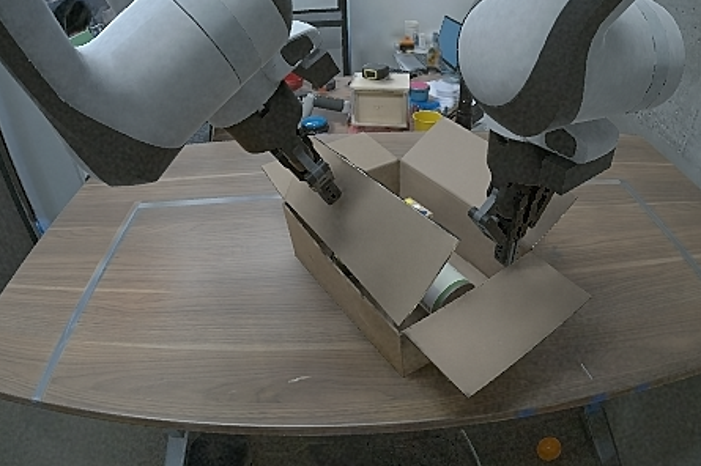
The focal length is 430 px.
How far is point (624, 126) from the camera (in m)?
1.16
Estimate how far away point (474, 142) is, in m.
0.65
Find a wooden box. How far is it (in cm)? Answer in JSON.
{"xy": [386, 98], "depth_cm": 106.5}
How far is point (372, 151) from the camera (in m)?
0.70
